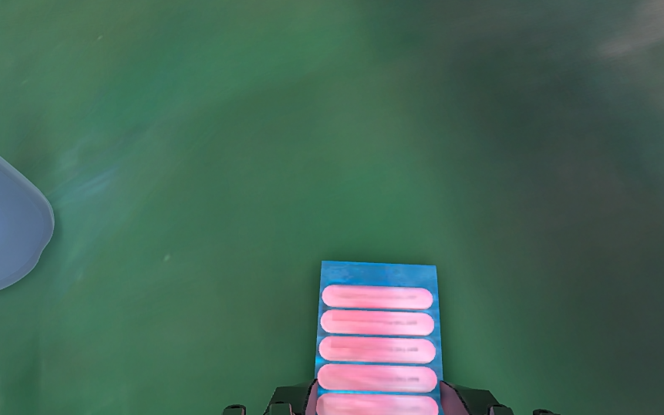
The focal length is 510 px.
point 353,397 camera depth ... 21.7 centimetres
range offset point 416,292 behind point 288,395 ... 5.6 centimetres
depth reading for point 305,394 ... 18.2 centimetres
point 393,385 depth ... 21.8 centimetres
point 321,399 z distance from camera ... 21.7 centimetres
